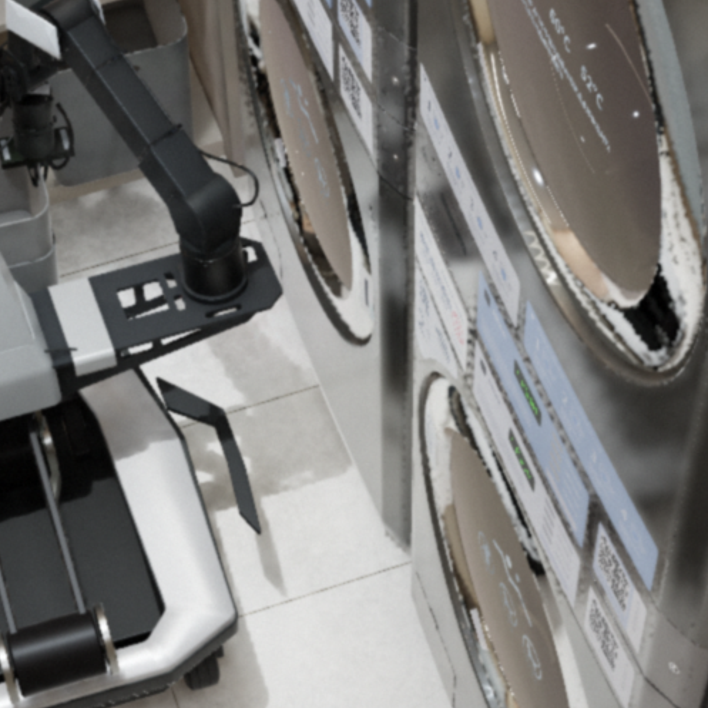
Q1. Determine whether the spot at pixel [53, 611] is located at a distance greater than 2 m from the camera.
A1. yes

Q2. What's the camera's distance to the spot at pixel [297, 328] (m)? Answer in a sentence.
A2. From the lens, the spot at pixel [297, 328] is about 3.56 m away.

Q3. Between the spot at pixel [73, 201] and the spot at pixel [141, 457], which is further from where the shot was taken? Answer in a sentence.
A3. Between the spot at pixel [141, 457] and the spot at pixel [73, 201], the object deeper in the scene is the spot at pixel [73, 201].

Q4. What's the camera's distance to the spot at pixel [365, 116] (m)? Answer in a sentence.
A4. The distance between the lens and the spot at pixel [365, 116] is 2.66 m.

